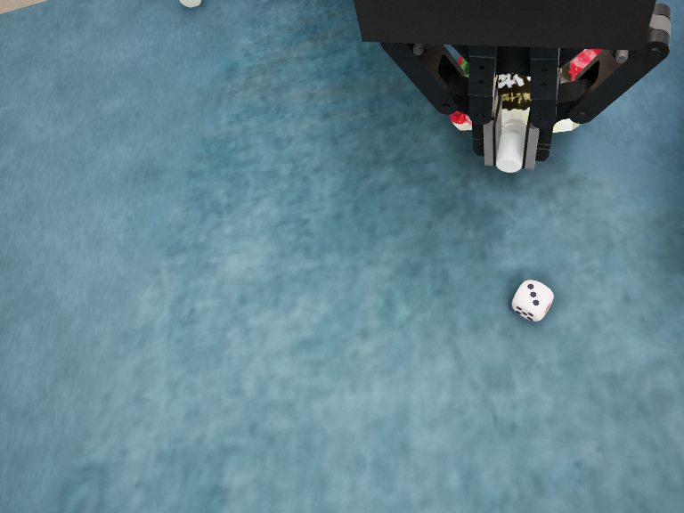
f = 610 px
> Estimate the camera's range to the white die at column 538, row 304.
approximately 330 mm
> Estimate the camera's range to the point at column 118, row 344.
approximately 402 mm
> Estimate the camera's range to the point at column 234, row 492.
approximately 342 mm
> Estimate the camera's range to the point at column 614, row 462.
approximately 305 mm
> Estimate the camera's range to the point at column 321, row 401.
approximately 353 mm
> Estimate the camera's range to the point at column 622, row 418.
approximately 313 mm
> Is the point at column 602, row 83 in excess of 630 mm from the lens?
no
